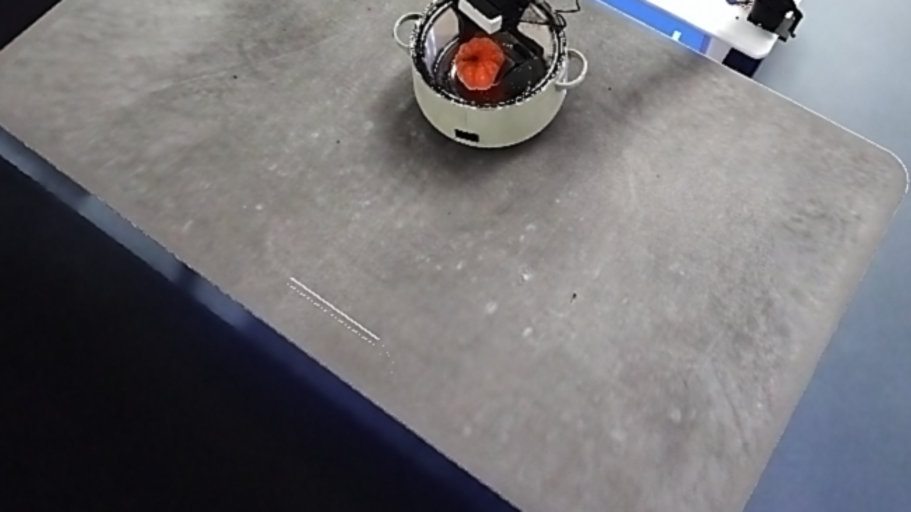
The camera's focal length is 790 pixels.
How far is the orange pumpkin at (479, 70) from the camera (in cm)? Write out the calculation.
Physical span ≈ 8.0 cm
Edge pixels: (479, 37), (479, 89)
Apparent span = 89 - 37 = 52 px
Distance from the camera = focal length * physical span / apparent span = 790 * 8.0 / 52 = 121.5 cm
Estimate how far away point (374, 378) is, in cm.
110.0
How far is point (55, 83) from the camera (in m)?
1.317
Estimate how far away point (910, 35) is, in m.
2.332
